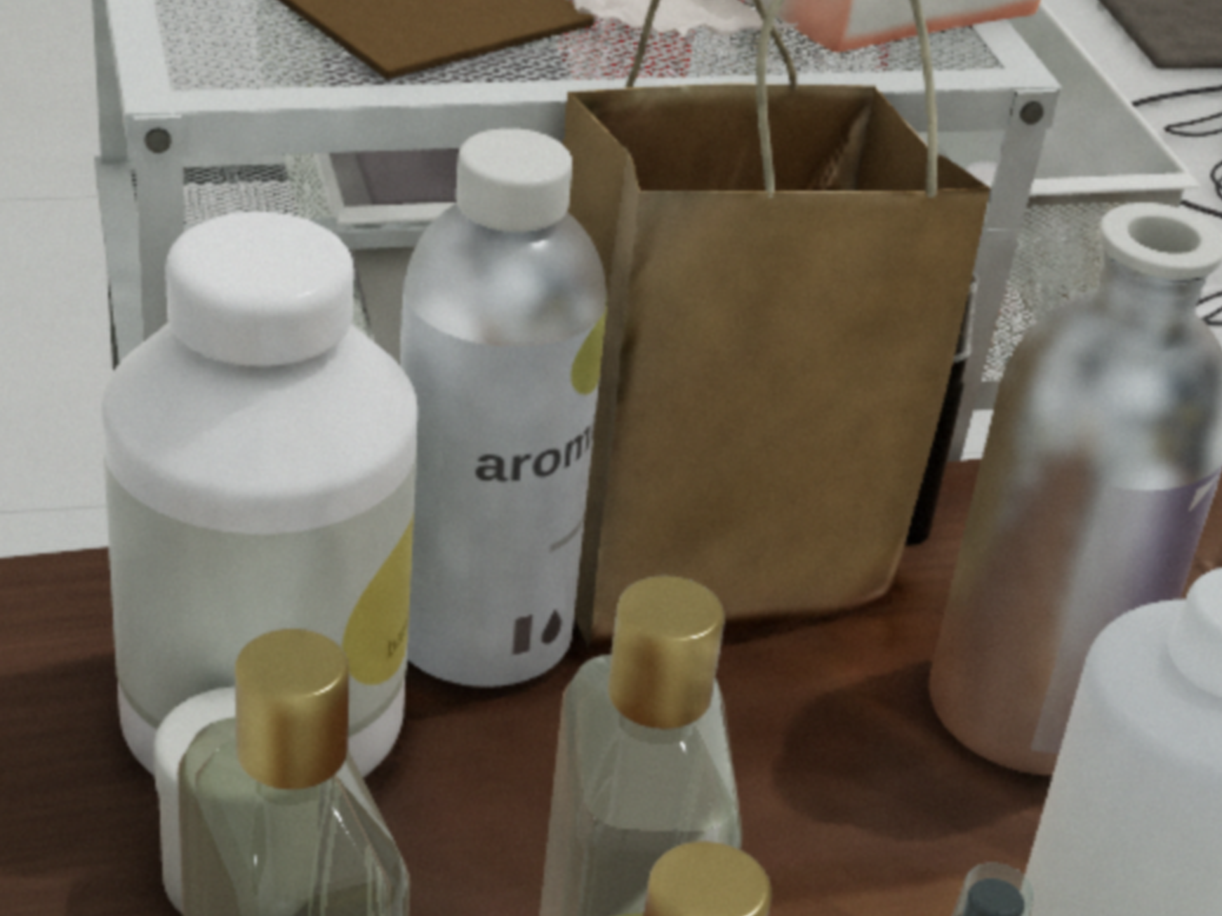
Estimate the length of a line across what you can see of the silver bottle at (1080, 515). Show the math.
Actual size ≈ 7.3 cm
Edge pixels: (975, 490), (1198, 544)
Apparent size = √((1198 - 975)² + (544 - 490)²) = 229 px
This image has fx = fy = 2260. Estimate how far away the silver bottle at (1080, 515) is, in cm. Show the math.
Distance from the camera = focal length × actual size / apparent size = 2260 × 7.3 / 229 = 72.0 cm
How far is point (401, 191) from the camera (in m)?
0.929
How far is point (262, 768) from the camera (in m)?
0.539
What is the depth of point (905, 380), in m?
0.778
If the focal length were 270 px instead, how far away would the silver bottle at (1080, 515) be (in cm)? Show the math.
Distance from the camera = focal length × actual size / apparent size = 270 × 7.3 / 229 = 8.6 cm
